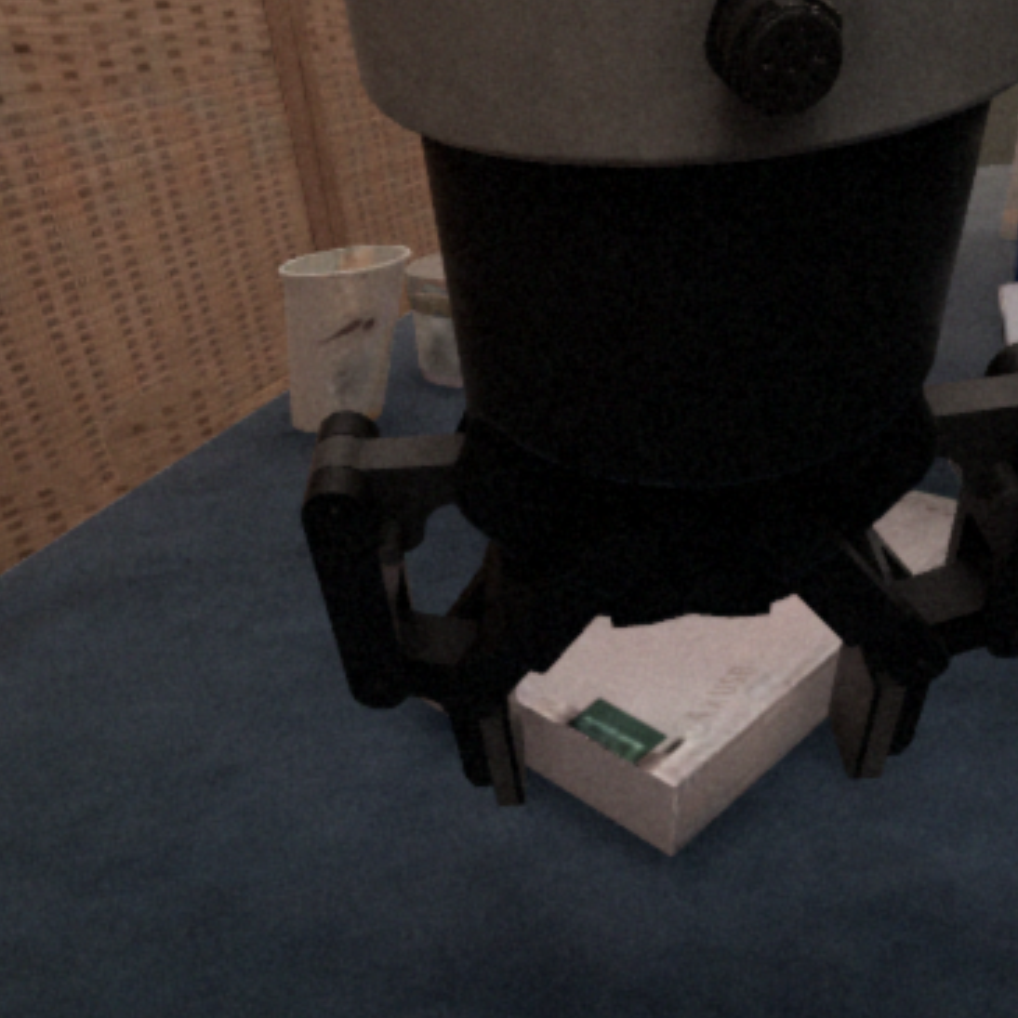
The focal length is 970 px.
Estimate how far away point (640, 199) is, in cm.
10.6
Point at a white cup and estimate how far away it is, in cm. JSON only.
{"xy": [361, 305], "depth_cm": 51.1}
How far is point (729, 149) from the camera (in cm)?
9.5
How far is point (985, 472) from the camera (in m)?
0.173
